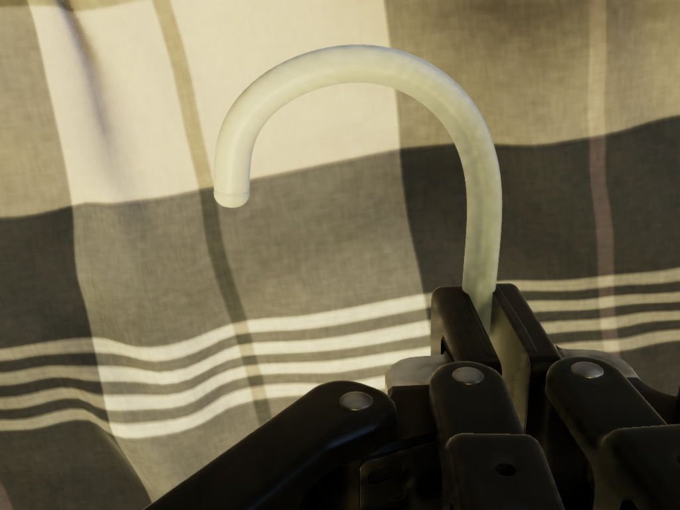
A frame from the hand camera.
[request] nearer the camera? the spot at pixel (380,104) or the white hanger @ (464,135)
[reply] The white hanger @ (464,135).
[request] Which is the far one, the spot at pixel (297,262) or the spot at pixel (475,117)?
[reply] The spot at pixel (297,262).
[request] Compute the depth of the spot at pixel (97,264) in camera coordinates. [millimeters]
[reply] About 300 millimetres.
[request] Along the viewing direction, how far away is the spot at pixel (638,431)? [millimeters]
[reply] About 99 millimetres.
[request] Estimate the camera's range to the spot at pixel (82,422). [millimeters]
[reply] About 331 millimetres.
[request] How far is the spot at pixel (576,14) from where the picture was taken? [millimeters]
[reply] About 276 millimetres.
